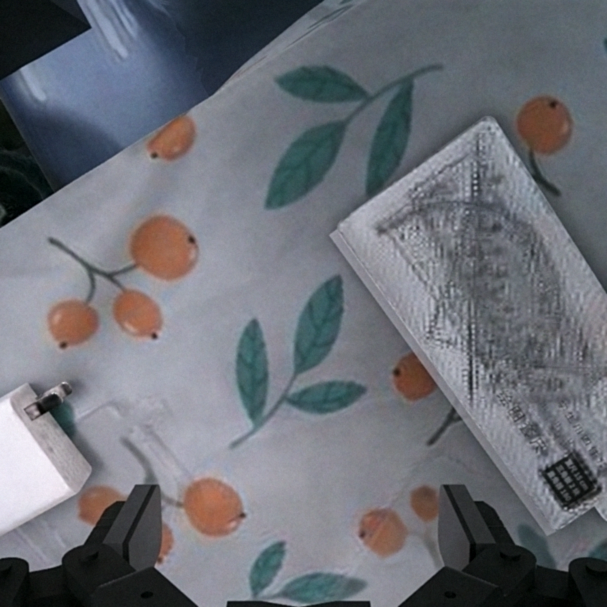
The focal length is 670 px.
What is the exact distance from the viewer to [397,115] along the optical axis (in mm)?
271

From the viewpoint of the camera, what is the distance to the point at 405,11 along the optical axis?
26.3 centimetres

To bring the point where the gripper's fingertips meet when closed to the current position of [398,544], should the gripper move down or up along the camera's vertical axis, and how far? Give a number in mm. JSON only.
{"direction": "down", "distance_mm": 49}

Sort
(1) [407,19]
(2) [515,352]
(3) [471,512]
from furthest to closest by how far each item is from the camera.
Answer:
(2) [515,352], (1) [407,19], (3) [471,512]

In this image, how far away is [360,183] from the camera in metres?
0.277

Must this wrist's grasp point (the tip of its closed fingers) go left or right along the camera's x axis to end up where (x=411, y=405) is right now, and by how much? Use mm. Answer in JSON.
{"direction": "right", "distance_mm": 49}

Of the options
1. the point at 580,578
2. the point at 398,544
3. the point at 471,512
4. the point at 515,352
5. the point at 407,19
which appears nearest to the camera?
the point at 580,578

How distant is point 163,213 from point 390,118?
0.328ft

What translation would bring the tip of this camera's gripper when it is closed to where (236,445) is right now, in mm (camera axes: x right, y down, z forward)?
(-29, 1, 91)

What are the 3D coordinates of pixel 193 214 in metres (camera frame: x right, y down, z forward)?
(-0.046, -0.037, 0.278)

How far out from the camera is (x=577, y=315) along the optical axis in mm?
283

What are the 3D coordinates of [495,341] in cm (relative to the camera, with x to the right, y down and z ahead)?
(8.2, 1.6, 28.5)

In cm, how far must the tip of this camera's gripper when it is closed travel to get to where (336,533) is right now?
11.1

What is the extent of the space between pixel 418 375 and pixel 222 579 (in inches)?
5.27

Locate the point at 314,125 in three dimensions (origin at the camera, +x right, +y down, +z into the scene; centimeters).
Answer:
(0.4, -7.2, 27.0)

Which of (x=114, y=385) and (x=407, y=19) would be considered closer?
(x=407, y=19)

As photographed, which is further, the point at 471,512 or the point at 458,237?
the point at 458,237

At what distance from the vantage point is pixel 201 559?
0.314 meters

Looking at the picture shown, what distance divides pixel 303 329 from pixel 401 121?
0.314 feet

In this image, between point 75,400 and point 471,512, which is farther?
point 75,400

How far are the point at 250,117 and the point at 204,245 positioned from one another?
5.5 cm

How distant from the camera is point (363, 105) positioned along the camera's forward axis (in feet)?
0.883

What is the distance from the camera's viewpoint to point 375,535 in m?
0.312

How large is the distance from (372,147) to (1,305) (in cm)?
16.7

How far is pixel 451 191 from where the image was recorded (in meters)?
0.272

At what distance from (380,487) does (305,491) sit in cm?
3.4

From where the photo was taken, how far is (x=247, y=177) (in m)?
0.275
